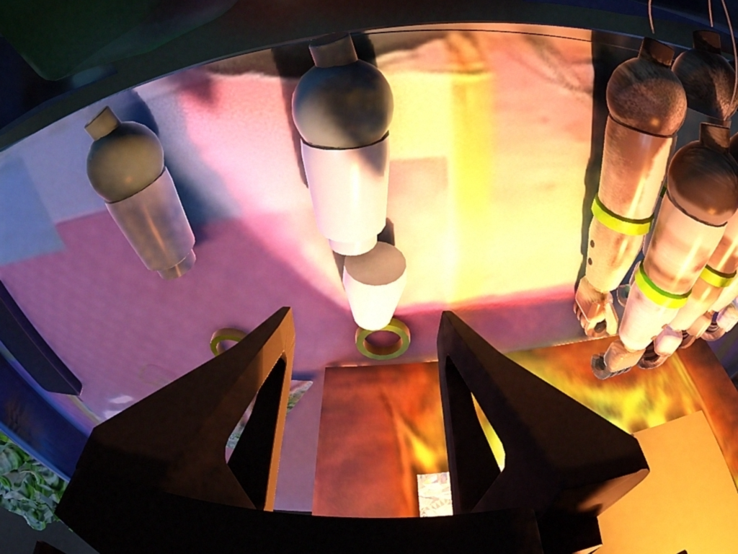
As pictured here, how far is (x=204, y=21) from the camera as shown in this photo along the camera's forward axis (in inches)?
24.69

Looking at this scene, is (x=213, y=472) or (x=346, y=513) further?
(x=346, y=513)

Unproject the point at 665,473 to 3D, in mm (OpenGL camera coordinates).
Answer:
(283, -188, -232)

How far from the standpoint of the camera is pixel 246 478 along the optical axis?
0.087 m

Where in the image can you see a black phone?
(39,355)

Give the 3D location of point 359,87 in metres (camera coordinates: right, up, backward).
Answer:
(-0.003, 0.060, -0.106)

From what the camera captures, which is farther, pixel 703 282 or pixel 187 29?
pixel 187 29

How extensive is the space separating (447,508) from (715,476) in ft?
1.003

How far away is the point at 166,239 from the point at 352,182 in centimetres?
9.0

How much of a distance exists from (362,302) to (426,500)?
295 mm

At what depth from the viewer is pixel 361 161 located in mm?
122

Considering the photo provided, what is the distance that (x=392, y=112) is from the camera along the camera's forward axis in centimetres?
12.0

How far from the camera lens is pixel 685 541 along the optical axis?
0.580 feet

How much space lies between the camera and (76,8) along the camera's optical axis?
1.150 ft

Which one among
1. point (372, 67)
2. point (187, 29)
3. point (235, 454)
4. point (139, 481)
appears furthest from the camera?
point (187, 29)

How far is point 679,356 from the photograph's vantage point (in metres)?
0.204

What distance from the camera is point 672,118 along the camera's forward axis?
0.098 metres

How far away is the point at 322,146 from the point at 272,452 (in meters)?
0.099
